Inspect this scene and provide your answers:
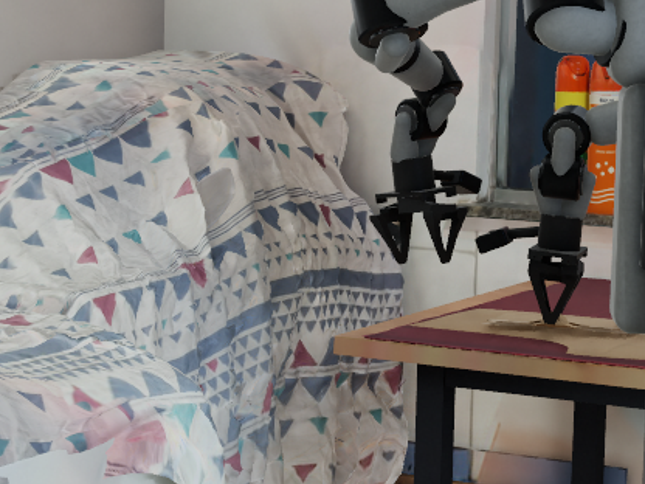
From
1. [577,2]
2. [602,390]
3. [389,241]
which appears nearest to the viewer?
[577,2]

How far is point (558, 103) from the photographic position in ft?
11.92

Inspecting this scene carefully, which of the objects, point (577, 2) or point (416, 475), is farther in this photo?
point (416, 475)

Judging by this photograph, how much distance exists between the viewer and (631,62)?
8.506 feet

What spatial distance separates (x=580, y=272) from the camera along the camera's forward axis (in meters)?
3.03

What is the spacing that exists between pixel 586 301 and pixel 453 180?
33.3 centimetres

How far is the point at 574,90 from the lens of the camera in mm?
3620

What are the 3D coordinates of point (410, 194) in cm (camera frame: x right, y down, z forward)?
(11.9, -6.4, 311.2)

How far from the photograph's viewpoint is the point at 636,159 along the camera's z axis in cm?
259.8

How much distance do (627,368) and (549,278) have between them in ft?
0.76

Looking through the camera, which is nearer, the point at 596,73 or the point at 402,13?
the point at 402,13

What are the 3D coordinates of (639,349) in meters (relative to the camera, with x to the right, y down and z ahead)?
(0.405, 0.138, 2.931)

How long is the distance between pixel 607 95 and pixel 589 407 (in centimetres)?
48.9

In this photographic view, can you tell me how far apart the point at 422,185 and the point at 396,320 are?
19.5cm

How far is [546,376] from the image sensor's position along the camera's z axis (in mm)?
2893

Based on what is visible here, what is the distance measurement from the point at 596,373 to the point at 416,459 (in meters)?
0.34

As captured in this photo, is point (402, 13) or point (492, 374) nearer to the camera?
point (402, 13)

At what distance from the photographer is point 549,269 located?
118.80 inches

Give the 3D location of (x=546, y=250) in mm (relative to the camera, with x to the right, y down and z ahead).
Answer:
(293, 11, 3004)

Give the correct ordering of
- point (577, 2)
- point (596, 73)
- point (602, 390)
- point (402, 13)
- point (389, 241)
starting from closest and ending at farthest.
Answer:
point (577, 2) → point (402, 13) → point (602, 390) → point (389, 241) → point (596, 73)

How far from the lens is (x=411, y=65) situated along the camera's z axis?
9.649ft

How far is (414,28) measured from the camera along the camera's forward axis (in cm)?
279.7

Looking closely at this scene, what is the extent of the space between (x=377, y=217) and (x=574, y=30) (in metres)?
0.65
